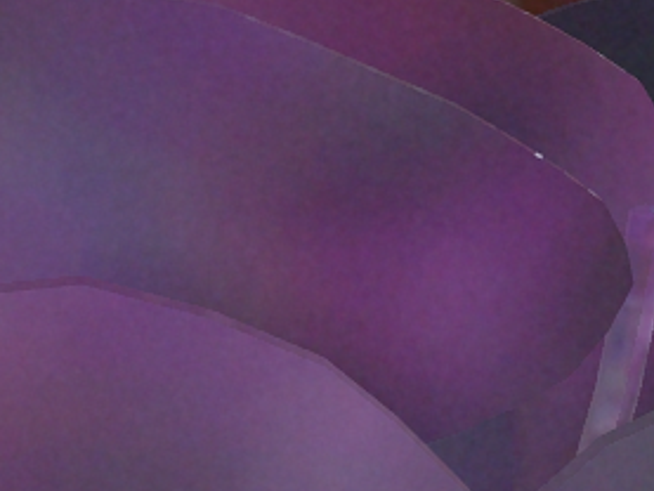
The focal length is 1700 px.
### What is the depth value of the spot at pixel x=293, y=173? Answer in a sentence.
Measured from the camera, the spot at pixel x=293, y=173 is 12.2 cm away.

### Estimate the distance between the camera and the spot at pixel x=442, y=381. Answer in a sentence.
The scene depth at the spot at pixel x=442, y=381 is 12.8 cm.

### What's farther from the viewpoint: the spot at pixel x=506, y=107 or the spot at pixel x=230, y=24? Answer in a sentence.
Of the spot at pixel x=506, y=107 and the spot at pixel x=230, y=24, the more remote from the camera is the spot at pixel x=506, y=107.

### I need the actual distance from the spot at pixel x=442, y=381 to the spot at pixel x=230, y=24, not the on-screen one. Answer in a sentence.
The estimated distance from the spot at pixel x=230, y=24 to the spot at pixel x=442, y=381 is 3.2 cm.

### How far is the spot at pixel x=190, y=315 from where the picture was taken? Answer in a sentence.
Measured from the camera, the spot at pixel x=190, y=315 is 8.2 cm away.

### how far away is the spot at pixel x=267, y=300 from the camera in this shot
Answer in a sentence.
The camera is separated from the spot at pixel x=267, y=300 by 12.7 cm.

